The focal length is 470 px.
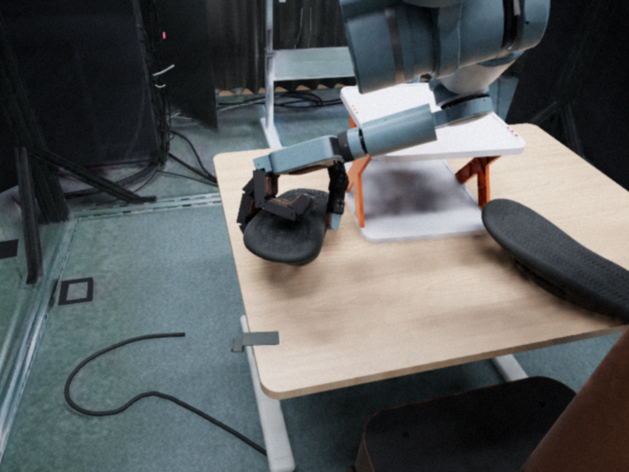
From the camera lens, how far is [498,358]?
1.33 meters

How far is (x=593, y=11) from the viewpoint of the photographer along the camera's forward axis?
179.0 cm

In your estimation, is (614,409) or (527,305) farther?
(527,305)

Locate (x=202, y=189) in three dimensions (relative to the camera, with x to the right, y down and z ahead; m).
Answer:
(-0.474, -0.195, 1.941)

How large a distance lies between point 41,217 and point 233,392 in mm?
1097

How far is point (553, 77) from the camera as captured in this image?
7.084 feet

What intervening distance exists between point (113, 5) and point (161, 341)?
1.19 meters

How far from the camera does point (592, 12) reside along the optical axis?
5.884 feet

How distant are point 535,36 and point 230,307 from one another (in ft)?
4.08

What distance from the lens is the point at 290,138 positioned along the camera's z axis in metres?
2.32

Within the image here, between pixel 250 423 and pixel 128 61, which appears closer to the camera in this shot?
pixel 250 423

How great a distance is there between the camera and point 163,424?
1.15 meters

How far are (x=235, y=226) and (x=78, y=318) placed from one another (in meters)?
0.85

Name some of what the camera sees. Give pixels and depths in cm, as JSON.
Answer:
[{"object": "black flip flop", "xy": [600, 292], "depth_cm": 68.8}]

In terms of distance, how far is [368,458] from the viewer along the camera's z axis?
85.1 centimetres

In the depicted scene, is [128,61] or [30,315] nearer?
[30,315]

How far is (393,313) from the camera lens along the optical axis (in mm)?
692

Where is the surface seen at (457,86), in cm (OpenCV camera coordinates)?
(15.1, -15.9, 50.7)
